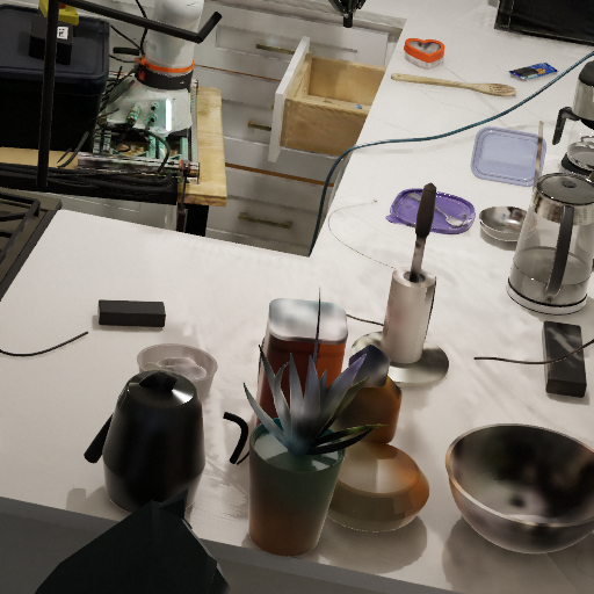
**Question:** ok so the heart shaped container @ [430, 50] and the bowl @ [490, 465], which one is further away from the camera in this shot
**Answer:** Farther: the heart shaped container

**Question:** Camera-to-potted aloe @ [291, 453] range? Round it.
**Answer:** Around 3.0 m.

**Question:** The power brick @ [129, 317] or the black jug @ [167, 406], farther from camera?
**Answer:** the power brick

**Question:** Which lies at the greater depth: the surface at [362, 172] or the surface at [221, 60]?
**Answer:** Probably the surface at [221, 60].

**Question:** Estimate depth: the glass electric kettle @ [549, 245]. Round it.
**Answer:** 3.8 m.

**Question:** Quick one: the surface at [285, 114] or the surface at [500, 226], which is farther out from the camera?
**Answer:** The surface at [285, 114], it's more distant.

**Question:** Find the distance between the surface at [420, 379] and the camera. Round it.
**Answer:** I'd say 3.5 m.

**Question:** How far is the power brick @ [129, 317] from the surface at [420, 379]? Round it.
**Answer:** Around 0.5 m, point to point.

